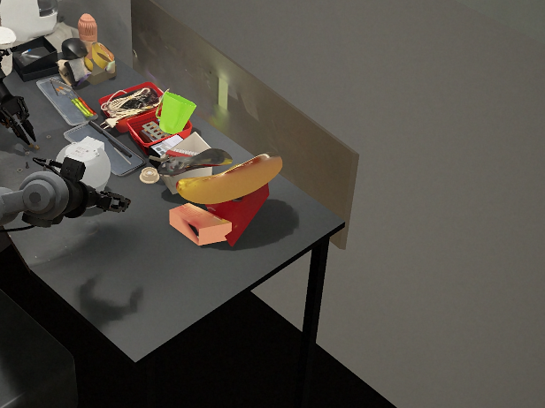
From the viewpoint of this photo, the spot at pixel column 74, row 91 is 9 feet away.
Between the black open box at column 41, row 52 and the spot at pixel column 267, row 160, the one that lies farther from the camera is the black open box at column 41, row 52.
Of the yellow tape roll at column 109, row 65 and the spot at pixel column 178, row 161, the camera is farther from the yellow tape roll at column 109, row 65.
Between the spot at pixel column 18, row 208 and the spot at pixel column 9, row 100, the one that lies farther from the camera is the spot at pixel column 9, row 100.
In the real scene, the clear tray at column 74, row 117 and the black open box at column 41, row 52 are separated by 1 foot, point to point.
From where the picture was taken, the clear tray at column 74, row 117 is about 9 feet away.
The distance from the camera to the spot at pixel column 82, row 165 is 7 feet.
